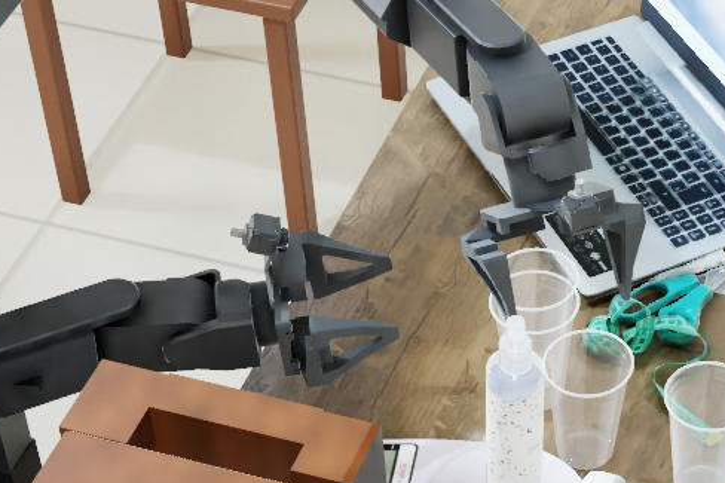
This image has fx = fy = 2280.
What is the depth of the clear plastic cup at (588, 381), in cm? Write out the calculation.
True span ≈ 12.5 cm
Edge pixels: (588, 329), (588, 469)
Apparent span = 469 - 329 = 140 px
Depth = focal length × true span / apparent span = 2280 × 12.5 / 140 = 203.6 cm
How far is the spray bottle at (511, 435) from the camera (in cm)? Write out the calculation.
True span ≈ 4.6 cm
Edge pixels: (485, 435), (541, 435)
Apparent span = 541 - 485 = 56 px
Depth = focal length × true span / apparent span = 2280 × 4.6 / 56 = 187.3 cm
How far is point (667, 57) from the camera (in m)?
2.388
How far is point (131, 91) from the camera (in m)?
3.590
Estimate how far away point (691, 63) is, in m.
2.365
